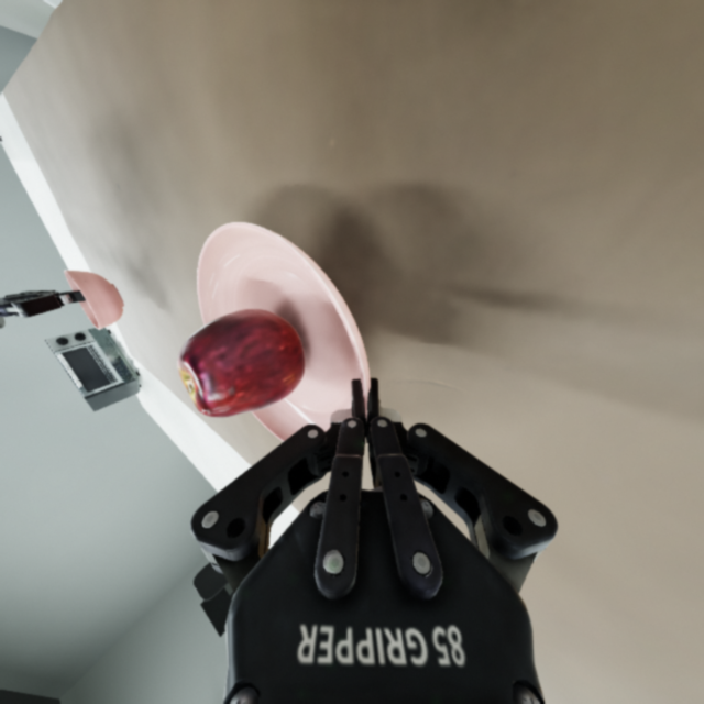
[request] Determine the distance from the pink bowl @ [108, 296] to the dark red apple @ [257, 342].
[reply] 0.534 m
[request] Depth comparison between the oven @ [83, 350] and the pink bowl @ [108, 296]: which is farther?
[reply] the oven
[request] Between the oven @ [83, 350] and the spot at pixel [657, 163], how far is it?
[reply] 1.559 m
